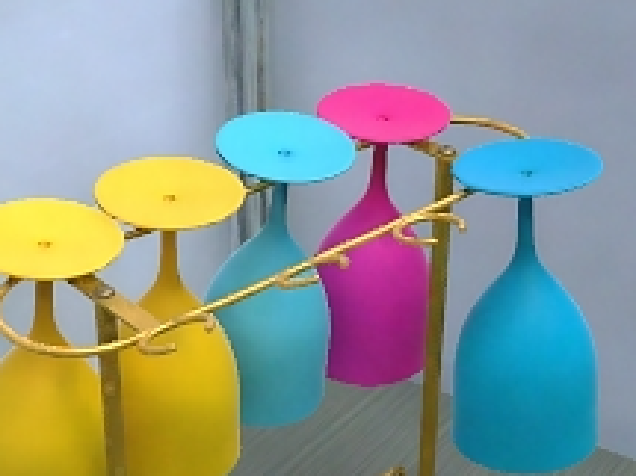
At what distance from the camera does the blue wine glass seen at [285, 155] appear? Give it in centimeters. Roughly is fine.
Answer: It's about 71 centimeters away.
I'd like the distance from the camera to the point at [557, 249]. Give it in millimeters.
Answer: 1052 millimeters.
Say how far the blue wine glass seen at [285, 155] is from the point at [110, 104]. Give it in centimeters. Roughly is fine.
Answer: ~35 centimeters
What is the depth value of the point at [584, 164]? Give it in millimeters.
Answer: Roughly 684 millimeters from the viewpoint.
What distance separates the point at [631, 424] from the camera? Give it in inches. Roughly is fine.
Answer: Close to 42 inches.
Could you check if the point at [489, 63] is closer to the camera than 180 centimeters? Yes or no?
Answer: yes
